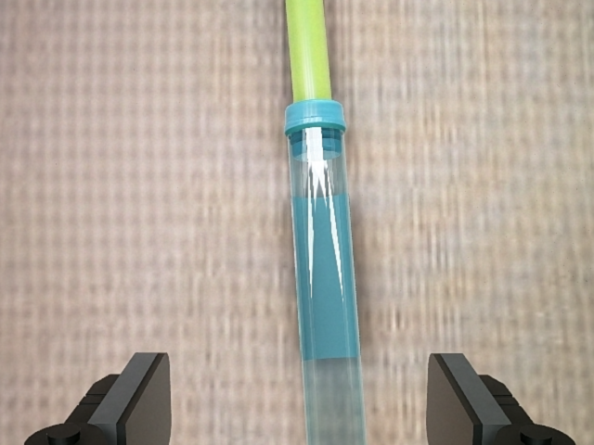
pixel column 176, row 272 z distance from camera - 33.8 centimetres
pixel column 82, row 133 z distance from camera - 34.9 centimetres
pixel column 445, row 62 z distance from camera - 35.1 centimetres
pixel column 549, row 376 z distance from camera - 32.9 centimetres
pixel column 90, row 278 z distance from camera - 33.8 centimetres
